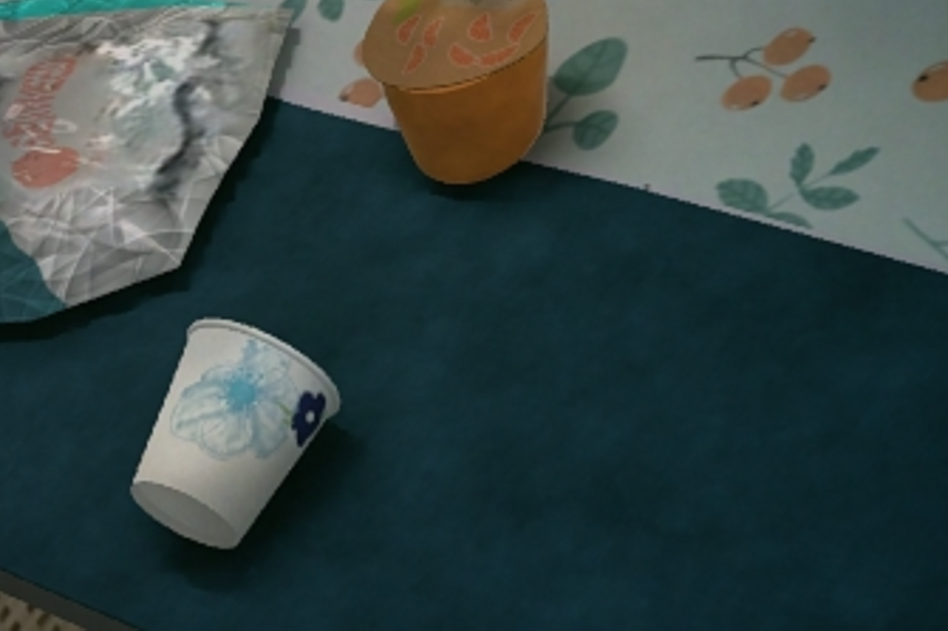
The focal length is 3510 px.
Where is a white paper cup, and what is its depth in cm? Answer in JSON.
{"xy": [270, 406], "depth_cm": 133.7}
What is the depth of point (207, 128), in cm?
152.1
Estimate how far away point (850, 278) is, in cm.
132.3
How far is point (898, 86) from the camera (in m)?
1.388
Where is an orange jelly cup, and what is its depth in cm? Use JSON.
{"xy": [459, 114], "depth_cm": 142.0}
